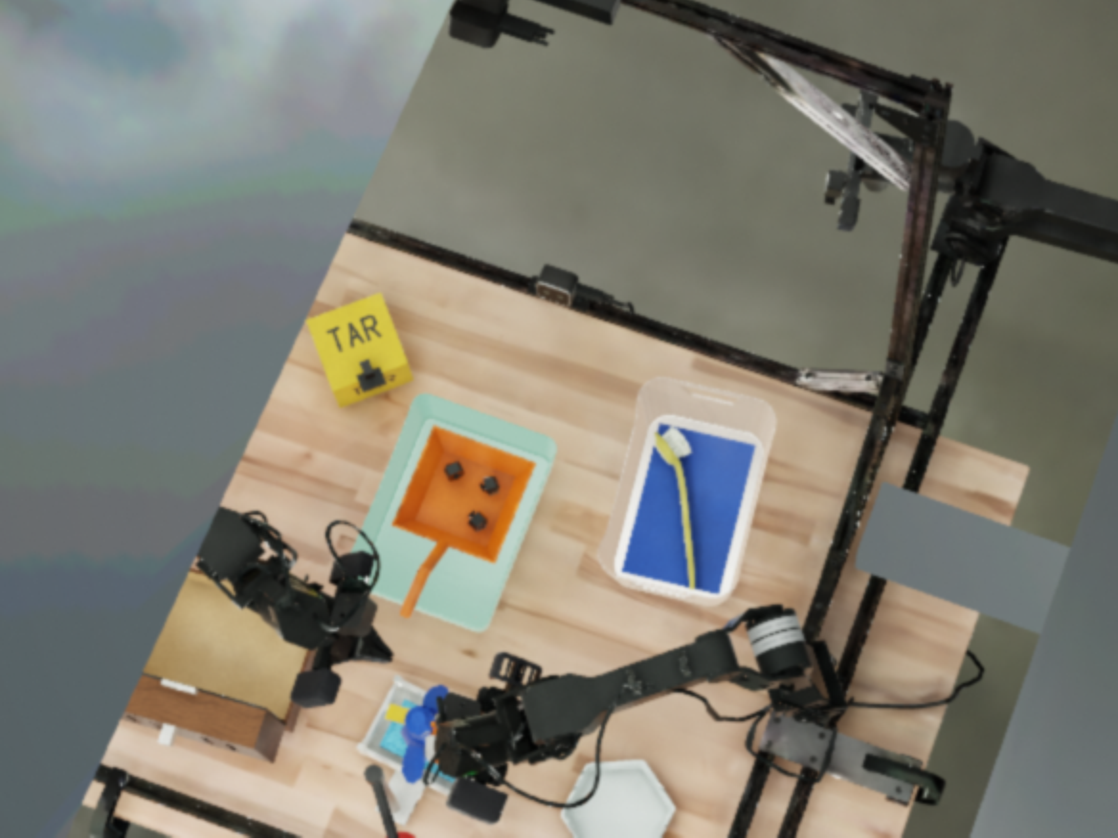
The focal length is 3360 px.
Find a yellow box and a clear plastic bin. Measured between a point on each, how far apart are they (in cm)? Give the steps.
Yellow box: at (378, 360), depth: about 403.0 cm
Clear plastic bin: at (663, 400), depth: about 404.6 cm
Gap in the image plane: about 34.5 cm
Depth gap = 404.6 - 403.0 = 1.6 cm
Total distance = sqrt(gap in the image plane^2 + depth gap^2) = sqrt(34.5^2 + 1.6^2) = 34.5 cm
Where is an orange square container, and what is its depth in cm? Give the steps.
Position in the image: (429, 506)
Edges: (398, 510), (499, 552)
Apparent span = sqrt((499 - 398)^2 + (552 - 510)^2) = 109 px
Actual span: about 13.2 cm
Depth = focal length * actual span / apparent span = 3360 * 13.2 / 109 = 406.9 cm
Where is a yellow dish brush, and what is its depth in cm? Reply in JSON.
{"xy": [670, 452], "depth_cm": 403.1}
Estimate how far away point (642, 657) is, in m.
4.003
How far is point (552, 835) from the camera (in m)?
3.944
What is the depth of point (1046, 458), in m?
4.934
